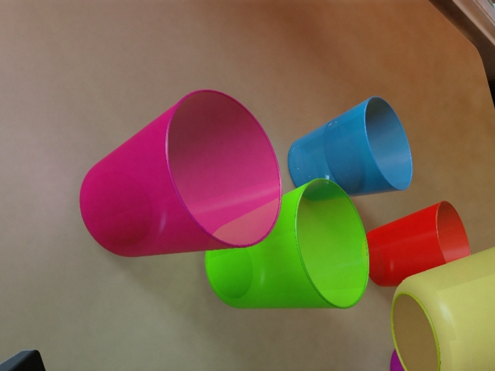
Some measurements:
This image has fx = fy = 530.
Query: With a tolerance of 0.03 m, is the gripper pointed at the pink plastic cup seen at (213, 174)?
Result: No.
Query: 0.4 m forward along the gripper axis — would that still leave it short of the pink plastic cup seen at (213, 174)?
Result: No.
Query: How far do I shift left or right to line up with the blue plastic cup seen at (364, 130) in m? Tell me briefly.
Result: About 0.055 m right, I think.
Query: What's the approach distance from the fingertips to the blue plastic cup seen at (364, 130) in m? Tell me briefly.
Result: Around 0.280 m to go.
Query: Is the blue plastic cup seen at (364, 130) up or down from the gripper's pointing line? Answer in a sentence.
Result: The gripper should go down.
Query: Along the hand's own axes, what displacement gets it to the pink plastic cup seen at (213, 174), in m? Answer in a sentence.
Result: You'd move 0.043 m left, 0.050 m down and 0.193 m forward.
